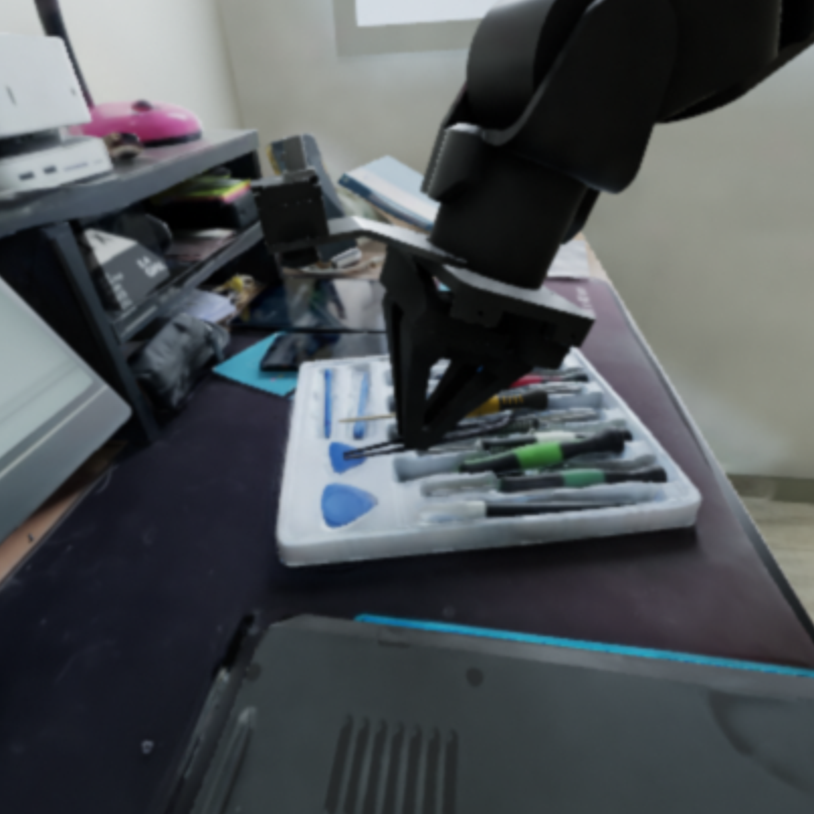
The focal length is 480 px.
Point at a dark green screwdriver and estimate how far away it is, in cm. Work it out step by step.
Position in the image: (651, 475)
Endpoints: (434, 494), (666, 470)
Apparent size = √((666 - 434)² + (494 - 470)²) = 233 px
Real size ≈ 13.8 cm
Distance = focal length × real size / apparent size = 480 × 13.8 / 233 = 28.4 cm
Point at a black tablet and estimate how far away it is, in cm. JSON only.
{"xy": [344, 312], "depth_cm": 51.3}
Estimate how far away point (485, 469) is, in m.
0.295
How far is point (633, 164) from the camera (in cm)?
17.8
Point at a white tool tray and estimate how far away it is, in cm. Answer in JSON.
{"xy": [310, 465], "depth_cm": 29.8}
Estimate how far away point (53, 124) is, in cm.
28.2
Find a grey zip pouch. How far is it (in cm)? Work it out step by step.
Position in the image: (188, 346)
Endpoints: (155, 335), (197, 386)
Apparent size = √((197 - 155)² + (386 - 335)²) = 66 px
Real size ≈ 5.5 cm
Distance = focal length × real size / apparent size = 480 × 5.5 / 66 = 40.0 cm
